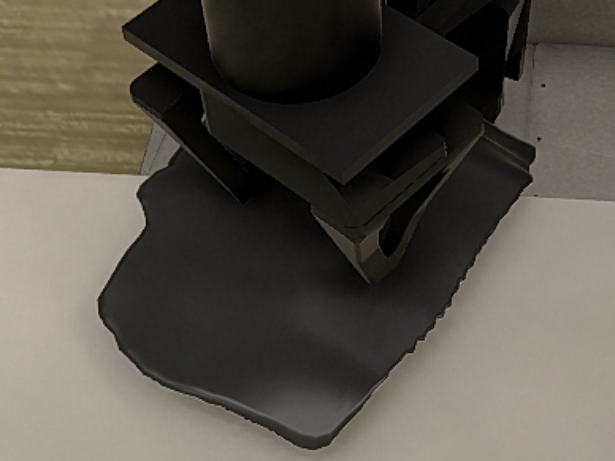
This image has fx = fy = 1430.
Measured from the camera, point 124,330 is 21 inches away.
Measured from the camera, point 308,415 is 20 inches away.
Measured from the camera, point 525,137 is 51 inches away.
